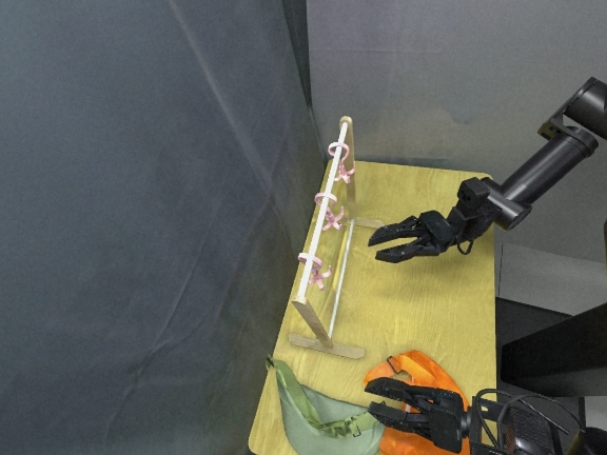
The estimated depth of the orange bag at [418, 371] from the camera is 32 in.
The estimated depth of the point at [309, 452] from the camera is 31 in.
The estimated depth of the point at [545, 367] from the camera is 37 in.
